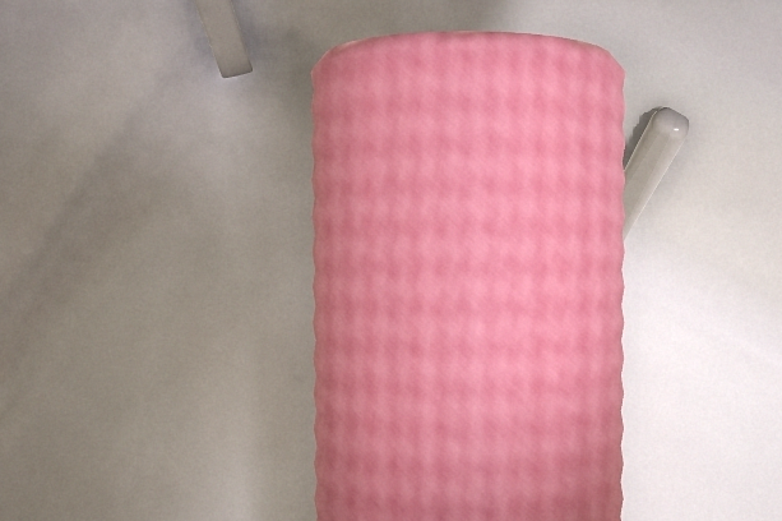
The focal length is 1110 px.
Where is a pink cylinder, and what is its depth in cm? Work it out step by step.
Location: (473, 492)
Endpoints: (312, 321), (623, 321)
Size in the image = 623 - 312 = 311 px
Actual size ≈ 2.2 cm
Depth = focal length * actual size / size in the image = 1110 * 2.2 / 311 = 7.9 cm
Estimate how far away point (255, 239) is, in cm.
15.0
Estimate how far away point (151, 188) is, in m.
0.150
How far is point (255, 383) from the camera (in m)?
0.145
